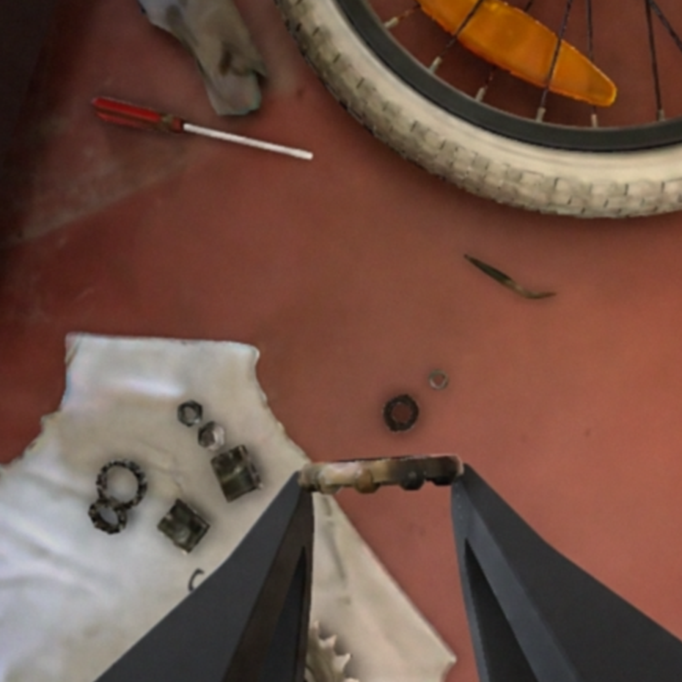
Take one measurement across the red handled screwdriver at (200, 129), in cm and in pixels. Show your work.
Physical span ≈ 13.8 cm
Opposite edges: (89, 105), (312, 154)
Apparent span = √((312 - 89)² + (154 - 105)²) = 228 px
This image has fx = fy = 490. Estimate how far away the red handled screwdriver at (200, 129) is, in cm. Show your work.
Depth = focal length × physical span / apparent span = 490 × 13.8 / 228 = 29.7 cm
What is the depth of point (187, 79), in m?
0.31
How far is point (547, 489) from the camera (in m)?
0.30
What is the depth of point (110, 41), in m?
0.31
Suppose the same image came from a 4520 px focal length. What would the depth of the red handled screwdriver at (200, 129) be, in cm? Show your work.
Depth = focal length × physical span / apparent span = 4520 × 13.8 / 228 = 273.6 cm
